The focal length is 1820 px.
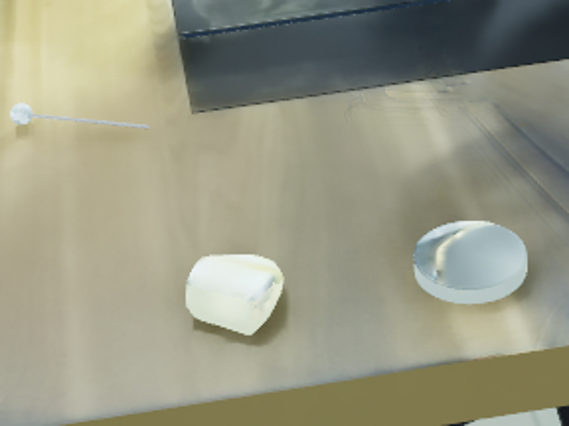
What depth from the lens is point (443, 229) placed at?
0.46m

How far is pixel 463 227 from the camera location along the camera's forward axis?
0.46 meters

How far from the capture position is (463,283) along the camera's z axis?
0.44m

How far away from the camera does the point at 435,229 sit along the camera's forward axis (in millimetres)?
462

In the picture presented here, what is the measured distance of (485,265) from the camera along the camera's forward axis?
448mm
